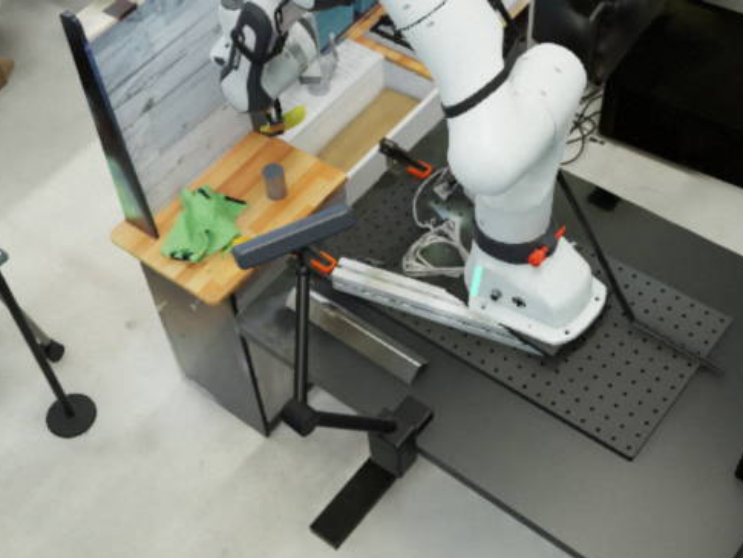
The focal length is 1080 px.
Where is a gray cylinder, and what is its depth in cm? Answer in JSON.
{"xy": [279, 189], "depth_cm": 209.4}
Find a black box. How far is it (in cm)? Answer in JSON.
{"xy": [742, 78], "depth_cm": 274.4}
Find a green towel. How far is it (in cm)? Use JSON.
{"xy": [218, 216], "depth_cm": 205.7}
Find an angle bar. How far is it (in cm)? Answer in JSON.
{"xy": [391, 356], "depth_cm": 168.6}
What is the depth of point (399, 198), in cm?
188.9
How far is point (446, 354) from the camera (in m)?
1.697
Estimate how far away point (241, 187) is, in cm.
214.6
